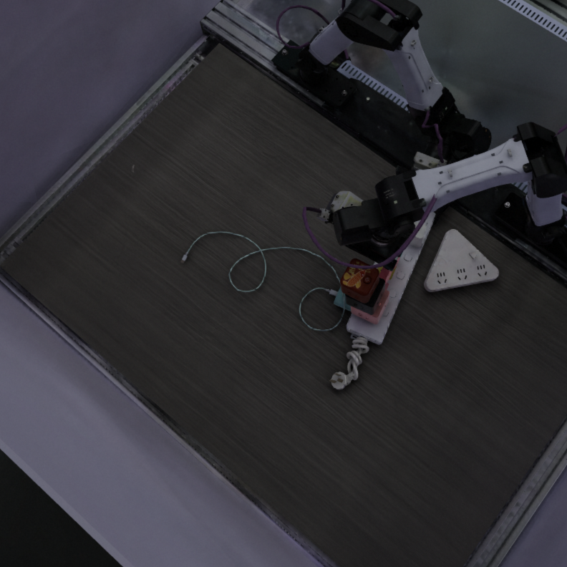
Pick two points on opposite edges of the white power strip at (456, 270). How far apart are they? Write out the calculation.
Actual span ~ 11.7 cm
Edge pixels: (438, 290), (477, 249)
Span in the image = sqrt((477 - 438)**2 + (290 - 249)**2) = 57 px
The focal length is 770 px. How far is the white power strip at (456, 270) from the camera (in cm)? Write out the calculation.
Depth = focal length * actual span / span in the image = 770 * 11.7 / 57 = 158.1 cm
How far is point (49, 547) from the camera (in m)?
2.15
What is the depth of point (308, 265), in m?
1.62
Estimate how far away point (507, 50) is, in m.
1.78
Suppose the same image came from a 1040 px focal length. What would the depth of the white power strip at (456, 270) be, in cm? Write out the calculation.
Depth = focal length * actual span / span in the image = 1040 * 11.7 / 57 = 213.5 cm
